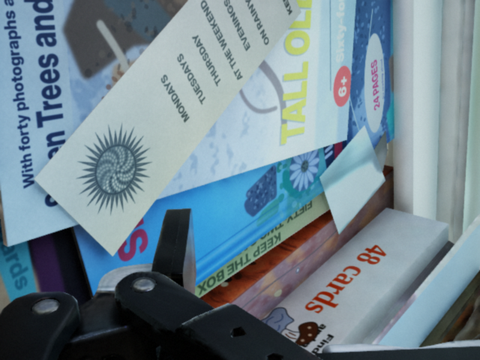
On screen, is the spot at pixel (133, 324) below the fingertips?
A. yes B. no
A.
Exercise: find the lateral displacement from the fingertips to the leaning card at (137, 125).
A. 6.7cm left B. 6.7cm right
A.
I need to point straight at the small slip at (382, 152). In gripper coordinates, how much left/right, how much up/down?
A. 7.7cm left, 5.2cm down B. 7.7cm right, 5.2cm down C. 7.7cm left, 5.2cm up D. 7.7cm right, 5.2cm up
B.
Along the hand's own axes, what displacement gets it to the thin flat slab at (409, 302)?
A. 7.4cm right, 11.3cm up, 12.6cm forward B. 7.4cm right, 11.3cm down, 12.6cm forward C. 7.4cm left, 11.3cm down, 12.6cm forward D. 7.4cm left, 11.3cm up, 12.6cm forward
B.
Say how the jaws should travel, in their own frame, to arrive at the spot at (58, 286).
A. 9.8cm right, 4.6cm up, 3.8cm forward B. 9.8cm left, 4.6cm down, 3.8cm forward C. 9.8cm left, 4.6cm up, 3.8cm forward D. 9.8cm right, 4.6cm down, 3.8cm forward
B.
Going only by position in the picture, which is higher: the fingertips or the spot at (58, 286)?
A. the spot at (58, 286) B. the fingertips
B.
